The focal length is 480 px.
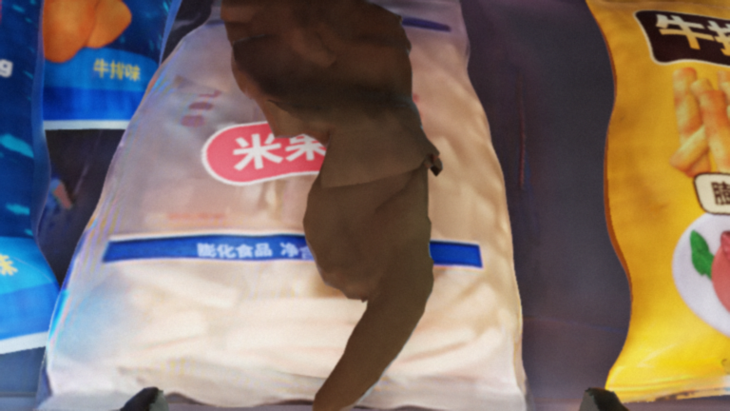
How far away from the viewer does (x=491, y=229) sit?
0.203 meters

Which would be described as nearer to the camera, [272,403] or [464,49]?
[272,403]

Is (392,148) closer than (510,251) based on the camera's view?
Yes

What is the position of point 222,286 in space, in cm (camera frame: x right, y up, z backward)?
(-5.7, -3.2, -19.1)

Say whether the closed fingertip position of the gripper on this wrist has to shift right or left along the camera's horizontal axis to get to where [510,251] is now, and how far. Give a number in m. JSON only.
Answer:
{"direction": "right", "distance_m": 0.061}

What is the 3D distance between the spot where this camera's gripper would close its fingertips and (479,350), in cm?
9.1

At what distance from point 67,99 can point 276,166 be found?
13.4 centimetres

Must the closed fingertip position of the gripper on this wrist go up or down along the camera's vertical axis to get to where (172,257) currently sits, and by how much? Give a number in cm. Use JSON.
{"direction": "up", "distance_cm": 2.1}

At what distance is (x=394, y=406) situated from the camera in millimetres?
173

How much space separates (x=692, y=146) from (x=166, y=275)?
0.219 m

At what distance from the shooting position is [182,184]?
207mm

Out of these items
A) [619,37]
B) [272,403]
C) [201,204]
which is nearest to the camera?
[272,403]

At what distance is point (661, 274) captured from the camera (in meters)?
0.178

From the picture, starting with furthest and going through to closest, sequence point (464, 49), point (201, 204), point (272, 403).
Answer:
point (464, 49)
point (201, 204)
point (272, 403)

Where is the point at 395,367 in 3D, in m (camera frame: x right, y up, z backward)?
(0.012, -0.062, -0.183)

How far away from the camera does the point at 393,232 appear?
0.171 metres

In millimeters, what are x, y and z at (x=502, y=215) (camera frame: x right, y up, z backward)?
(61, -4, -213)

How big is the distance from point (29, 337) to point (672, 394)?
0.247 metres

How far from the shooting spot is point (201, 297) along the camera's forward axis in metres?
0.192

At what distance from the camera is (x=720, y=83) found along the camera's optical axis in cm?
20.5

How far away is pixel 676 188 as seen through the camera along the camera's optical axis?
19.0 cm

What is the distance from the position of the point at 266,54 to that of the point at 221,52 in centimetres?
5.6

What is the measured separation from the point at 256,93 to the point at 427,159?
81mm

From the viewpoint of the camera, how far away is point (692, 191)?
18.7cm

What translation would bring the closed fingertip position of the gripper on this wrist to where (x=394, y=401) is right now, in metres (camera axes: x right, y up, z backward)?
(0.009, -0.030, -0.076)

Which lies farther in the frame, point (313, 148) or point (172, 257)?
point (313, 148)

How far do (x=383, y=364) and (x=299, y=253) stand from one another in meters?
0.056
